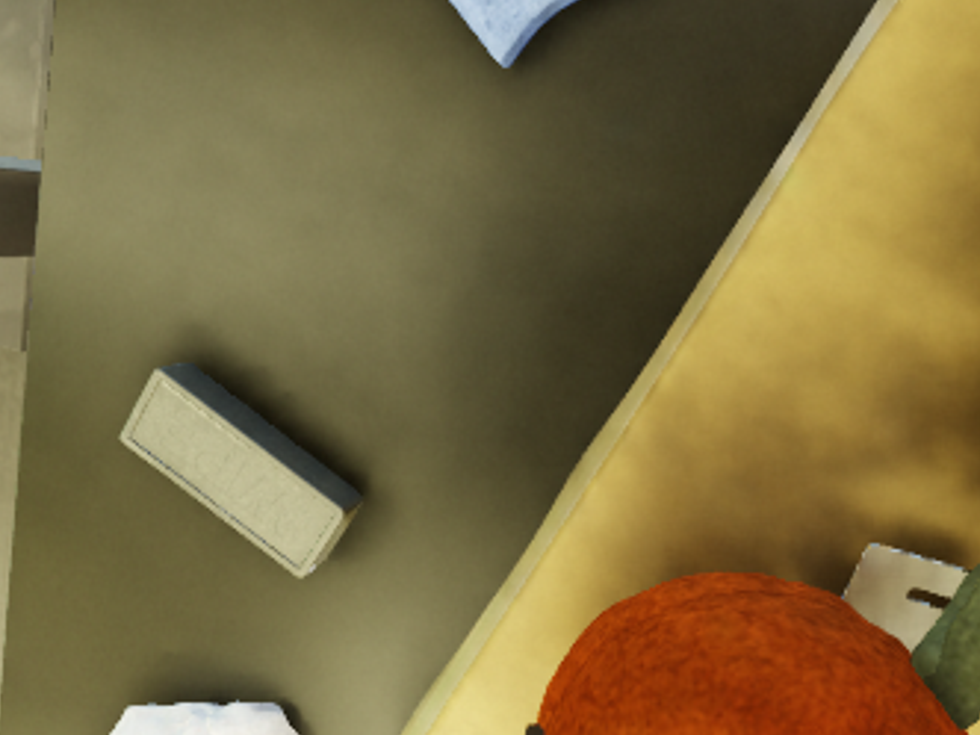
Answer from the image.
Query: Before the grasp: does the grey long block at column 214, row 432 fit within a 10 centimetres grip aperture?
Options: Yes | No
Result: Yes
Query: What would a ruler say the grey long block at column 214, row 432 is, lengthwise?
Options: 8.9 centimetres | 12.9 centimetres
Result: 12.9 centimetres
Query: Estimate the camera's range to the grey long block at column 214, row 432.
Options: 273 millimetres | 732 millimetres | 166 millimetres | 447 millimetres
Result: 447 millimetres
